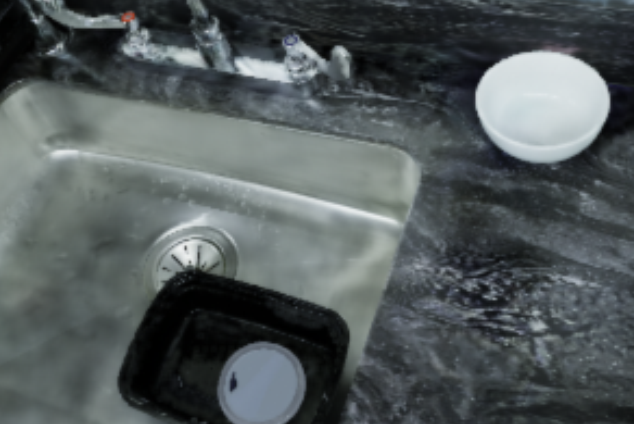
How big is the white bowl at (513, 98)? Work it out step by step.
True size ≈ 11.6 cm
Opposite edges: (475, 107), (609, 107)
Size in the image = 609 - 475 = 134 px
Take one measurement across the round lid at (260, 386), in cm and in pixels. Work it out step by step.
True size ≈ 9.2 cm
Opposite edges: (223, 368), (299, 406)
Size in the image = sqrt((299 - 223)^2 + (406 - 368)^2) = 85 px
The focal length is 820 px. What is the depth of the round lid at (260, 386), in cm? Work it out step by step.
Depth = focal length * true size / size in the image = 820 * 9.2 / 85 = 88.8 cm
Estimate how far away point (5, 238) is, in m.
1.03
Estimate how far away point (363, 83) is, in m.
0.88
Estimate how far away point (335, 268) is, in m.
0.91
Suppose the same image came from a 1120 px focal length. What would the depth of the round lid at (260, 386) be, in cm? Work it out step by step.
Depth = focal length * true size / size in the image = 1120 * 9.2 / 85 = 121.2 cm
